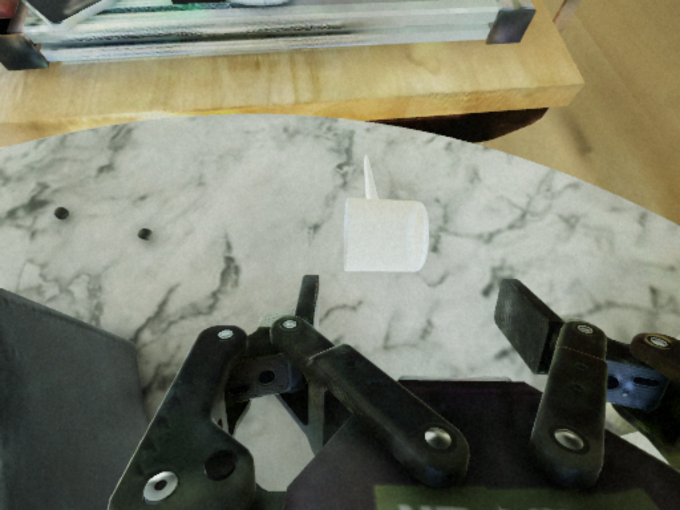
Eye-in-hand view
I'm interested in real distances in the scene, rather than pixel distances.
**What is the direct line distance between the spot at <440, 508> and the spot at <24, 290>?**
27.9 cm

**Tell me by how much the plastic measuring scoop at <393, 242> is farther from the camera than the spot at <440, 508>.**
15.0 cm

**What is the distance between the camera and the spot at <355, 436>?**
7.9 cm

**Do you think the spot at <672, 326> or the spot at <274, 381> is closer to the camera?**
the spot at <274, 381>

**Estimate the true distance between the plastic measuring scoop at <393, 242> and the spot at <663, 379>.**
13.1 cm

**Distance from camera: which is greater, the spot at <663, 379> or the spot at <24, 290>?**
the spot at <24, 290>

